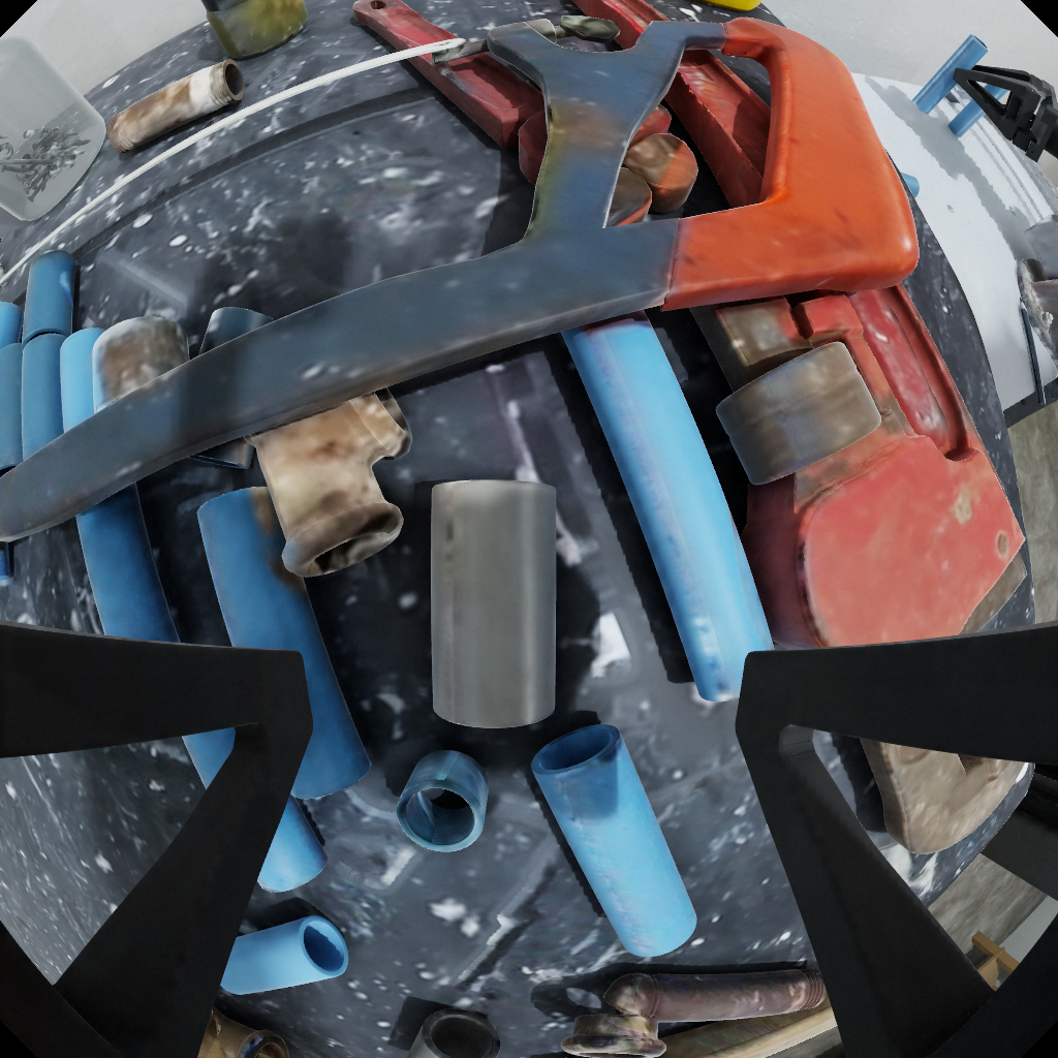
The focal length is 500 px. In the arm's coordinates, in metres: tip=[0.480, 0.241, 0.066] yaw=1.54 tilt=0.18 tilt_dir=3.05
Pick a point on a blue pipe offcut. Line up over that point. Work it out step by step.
Blue pipe offcut: pixel (600, 839)
Spot straight below the gripper: (523, 670)
Gap right in the picture ≈ 0.017 m
Gap up in the picture ≈ -0.041 m
Picture right, in the arm's axes = (cos(yaw), sin(yaw)) = (cos(1.54), sin(1.54)) = (0.031, 1.000)
Picture up, in the arm's axes = (-sin(yaw), cos(yaw)) = (-1.000, 0.031)
Move = gap right · picture right + gap up · picture up = 0.017 · (0.031, 1.000) + (-0.041) · (-1.000, 0.031) = (0.042, 0.016) m
Goal = tip + move = (0.480, 0.241) + (0.042, 0.016) = (0.522, 0.257) m
Distance to move = √(0.042² + 0.016²) = 0.045 m
Lined up to begin with (within 0.02 m)? 0.045 ≥ 0.02, so no
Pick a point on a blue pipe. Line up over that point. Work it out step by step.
Blue pipe: pixel (647, 394)
Spot straight below the gripper: (523, 670)
Gap right in the picture ≈ 0.026 m
Gap up in the picture ≈ 0.055 m
Picture right, in the arm's axes = (cos(yaw), sin(yaw)) = (cos(1.54), sin(1.54)) = (0.031, 1.000)
Picture up, in the arm's axes = (-sin(yaw), cos(yaw)) = (-1.000, 0.031)
Move = gap right · picture right + gap up · picture up = 0.026 · (0.031, 1.000) + 0.055 · (-1.000, 0.031) = (-0.054, 0.028) m
Goal = tip + move = (0.480, 0.241) + (-0.054, 0.028) = (0.426, 0.269) m
Distance to move = √((-0.054)² + 0.028²) = 0.061 m
Lined up to begin with (within 0.02 m)? 0.061 ≥ 0.02, so no
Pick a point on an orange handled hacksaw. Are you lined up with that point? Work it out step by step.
Orange handled hacksaw: pixel (799, 237)
Spot straight below the gripper: (523, 670)
Gap right in the picture ≈ 0.061 m
Gap up in the picture ≈ 0.091 m
Picture right, in the arm's axes = (cos(yaw), sin(yaw)) = (cos(1.54), sin(1.54)) = (0.031, 1.000)
Picture up, in the arm's axes = (-sin(yaw), cos(yaw)) = (-1.000, 0.031)
Move = gap right · picture right + gap up · picture up = 0.061 · (0.031, 1.000) + 0.091 · (-1.000, 0.031) = (-0.089, 0.064) m
Goal = tip + move = (0.480, 0.241) + (-0.089, 0.064) = (0.391, 0.305) m
Distance to move = √((-0.089)² + 0.064²) = 0.110 m
Lined up (within 0.02 m)? 0.110 ≥ 0.02, so no
